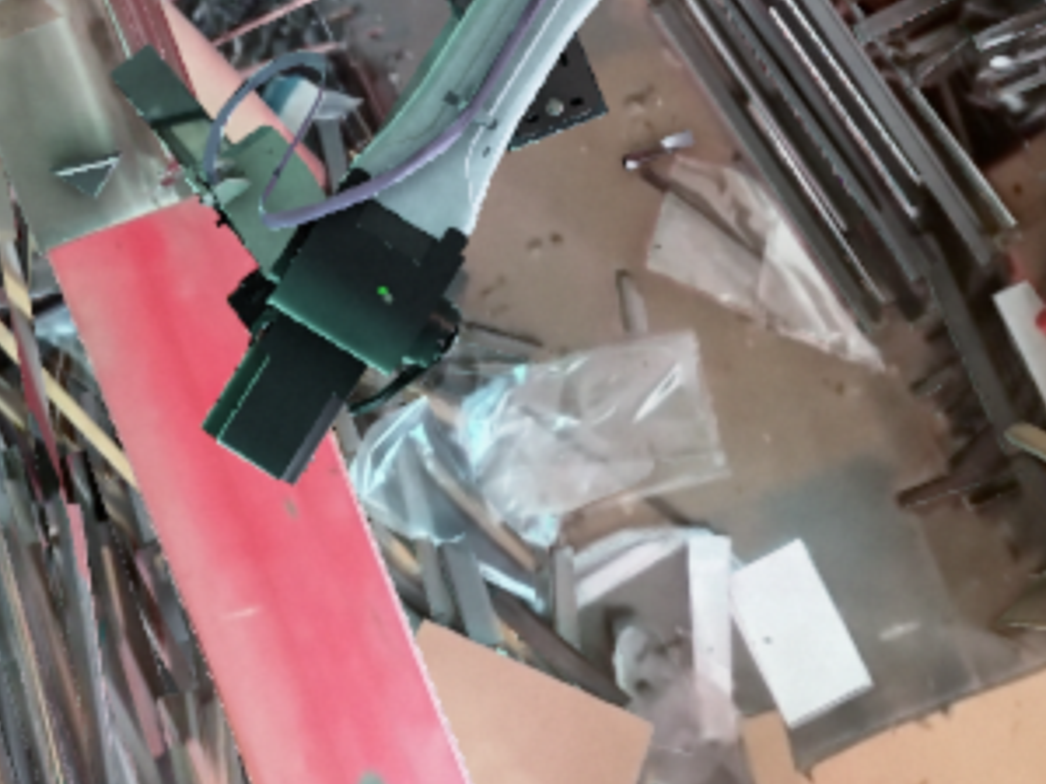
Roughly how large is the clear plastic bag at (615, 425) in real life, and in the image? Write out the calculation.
Physical span ≈ 30.2 cm
Edge pixels: (472, 456), (702, 407)
Span in pixels = √((702 - 472)² + (456 - 407)²) = 235 px
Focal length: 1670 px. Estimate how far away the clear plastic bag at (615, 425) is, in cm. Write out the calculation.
Depth = focal length · physical span / span in pixels = 1670 · 30.2 / 235 = 214.6 cm
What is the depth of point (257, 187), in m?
0.935
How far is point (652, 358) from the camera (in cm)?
210.7
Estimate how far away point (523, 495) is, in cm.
206.7
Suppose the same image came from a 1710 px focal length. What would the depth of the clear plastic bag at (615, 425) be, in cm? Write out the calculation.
Depth = focal length · physical span / span in pixels = 1710 · 30.2 / 235 = 219.8 cm
